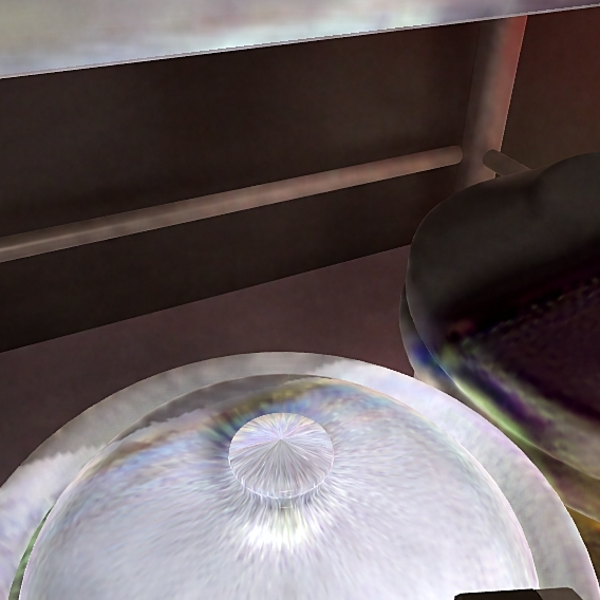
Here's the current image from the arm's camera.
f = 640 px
lens-to-surface at (x=262, y=187) distance: 0.56 meters
direct distance the surface at (x=118, y=447)–the surface at (x=457, y=525): 0.11 meters
sensor-to-surface at (x=152, y=386) distance: 0.27 meters
